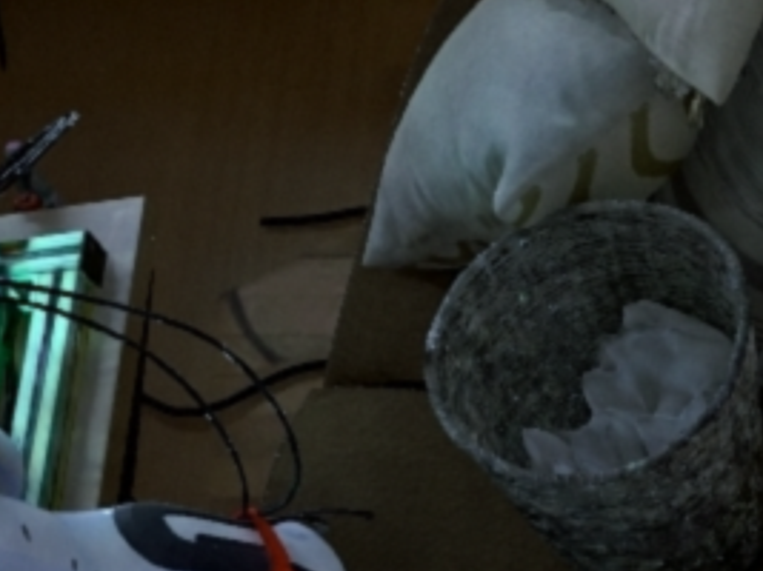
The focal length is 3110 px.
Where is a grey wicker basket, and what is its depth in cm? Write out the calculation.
Location: (650, 512)
Opposite edges: (441, 425), (759, 392)
Span in the image = √((759 − 441)² + (425 − 392)²) = 320 px
Real span ≈ 26.0 cm
Distance = focal length × real span ÷ span in the image = 3110 × 26.0 ÷ 320 = 252.7 cm
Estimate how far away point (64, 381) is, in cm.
261.9
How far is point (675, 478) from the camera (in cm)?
247.7
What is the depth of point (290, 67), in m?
3.75
